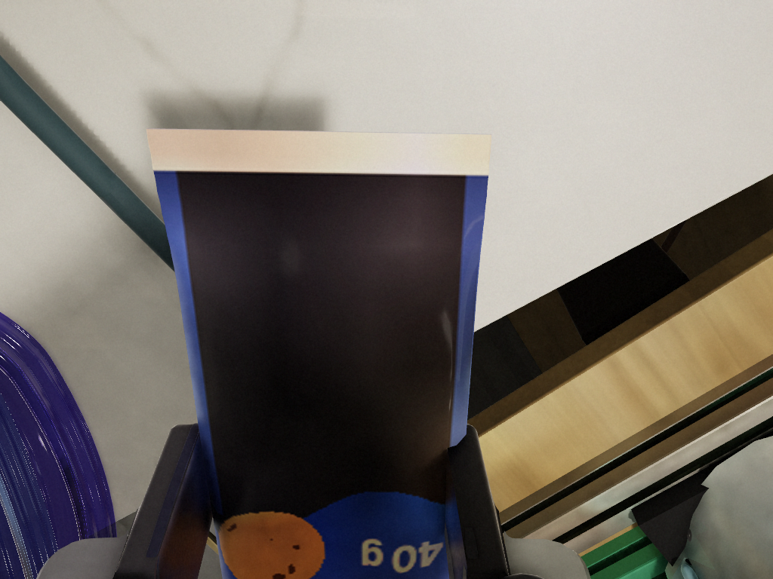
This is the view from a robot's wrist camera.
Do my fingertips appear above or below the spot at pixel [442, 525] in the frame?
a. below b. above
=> b
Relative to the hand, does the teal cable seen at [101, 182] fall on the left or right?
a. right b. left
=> b
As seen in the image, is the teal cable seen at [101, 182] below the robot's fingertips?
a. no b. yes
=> a
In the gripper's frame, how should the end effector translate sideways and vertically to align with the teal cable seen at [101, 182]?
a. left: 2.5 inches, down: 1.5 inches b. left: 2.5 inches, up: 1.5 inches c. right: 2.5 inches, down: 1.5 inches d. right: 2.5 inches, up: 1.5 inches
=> b
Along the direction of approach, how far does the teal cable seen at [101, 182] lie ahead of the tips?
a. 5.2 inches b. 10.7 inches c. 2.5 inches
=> c
